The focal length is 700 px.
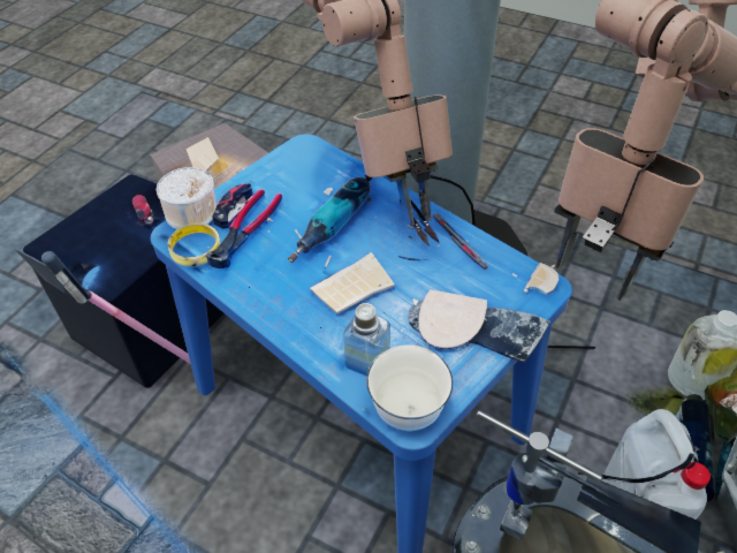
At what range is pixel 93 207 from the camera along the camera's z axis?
1574 mm

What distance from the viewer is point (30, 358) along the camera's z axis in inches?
66.44

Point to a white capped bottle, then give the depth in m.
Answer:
[713, 345], 1.436 m

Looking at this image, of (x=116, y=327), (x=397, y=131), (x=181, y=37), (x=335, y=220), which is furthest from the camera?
(x=181, y=37)

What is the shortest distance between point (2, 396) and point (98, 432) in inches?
10.32

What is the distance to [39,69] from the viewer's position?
2.540 m

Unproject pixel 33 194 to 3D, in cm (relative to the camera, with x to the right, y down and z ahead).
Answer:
(-99.1, -24.4, 208.6)

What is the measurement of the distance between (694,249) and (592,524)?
44.97 inches

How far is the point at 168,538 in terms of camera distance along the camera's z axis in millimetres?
1392

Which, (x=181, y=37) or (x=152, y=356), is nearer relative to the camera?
(x=152, y=356)

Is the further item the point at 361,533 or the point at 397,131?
the point at 361,533

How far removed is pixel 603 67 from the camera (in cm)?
249.1

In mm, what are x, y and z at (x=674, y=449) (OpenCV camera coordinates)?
(525, 298, 1212)

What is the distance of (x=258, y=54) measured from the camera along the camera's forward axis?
2.584 metres

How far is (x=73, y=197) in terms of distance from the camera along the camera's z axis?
2073 mm

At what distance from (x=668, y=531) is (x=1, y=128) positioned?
2297mm

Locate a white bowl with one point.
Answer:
(405,385)

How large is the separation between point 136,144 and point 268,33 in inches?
29.95

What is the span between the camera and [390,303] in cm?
114.3
